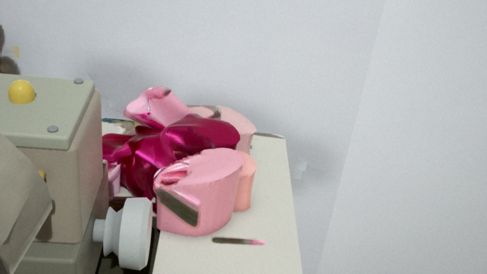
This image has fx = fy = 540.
The rolled pink cloth at (190, 206) less wide than 130 millimeters?
A) No
B) Yes
B) Yes
Between the sewing machine handwheel at (132, 220) and the rolled pink cloth at (190, 206), what's the distance?
A) 110 millimeters
B) 77 millimeters
A) 110 millimeters
Depth-wise, the sewing machine handwheel or the rolled pink cloth at (190, 206): which comes first?
A) the rolled pink cloth
B) the sewing machine handwheel
B) the sewing machine handwheel
